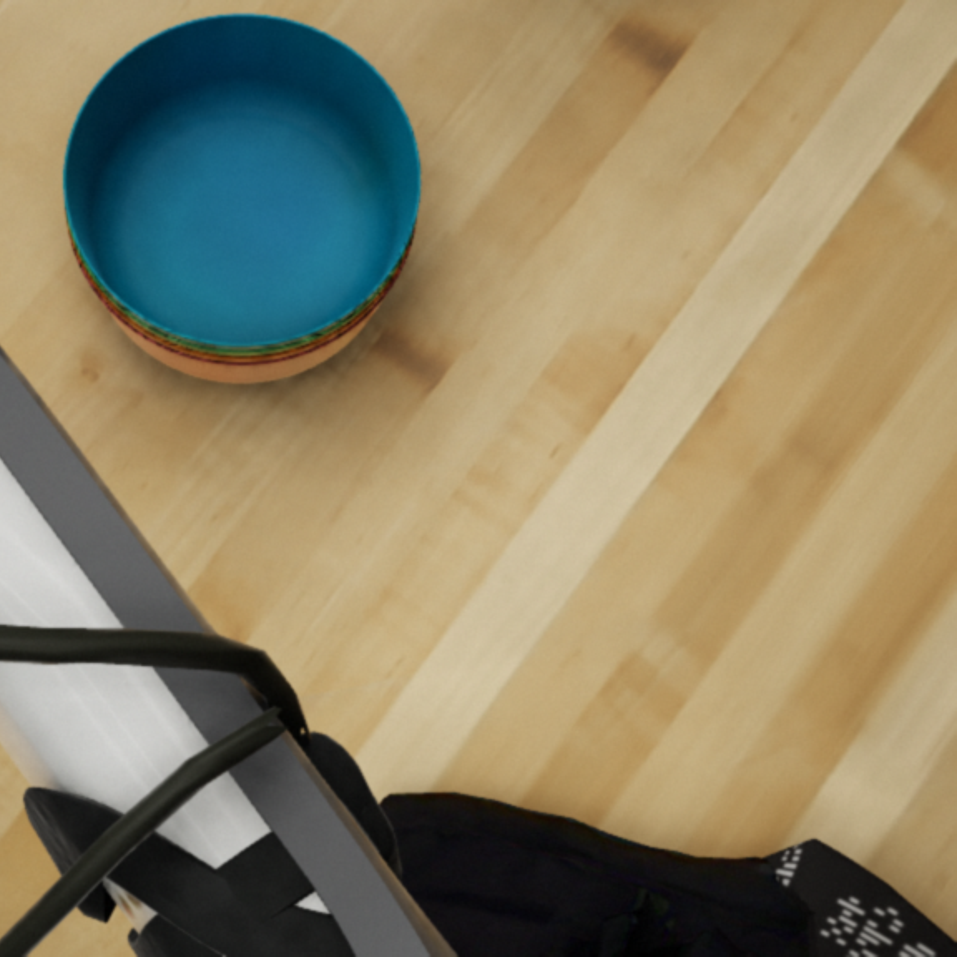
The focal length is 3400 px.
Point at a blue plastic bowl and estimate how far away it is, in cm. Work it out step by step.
Position in the image: (173, 208)
Edge pixels: (119, 303), (365, 58)
Apparent size = sqrt((365 - 119)^2 + (303 - 58)^2) = 347 px
True size: about 11.7 cm
Depth = focal length * true size / apparent size = 3400 * 11.7 / 347 = 114.6 cm
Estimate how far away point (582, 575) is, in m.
1.148
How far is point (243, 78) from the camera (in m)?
1.164
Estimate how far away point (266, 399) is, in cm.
116.4
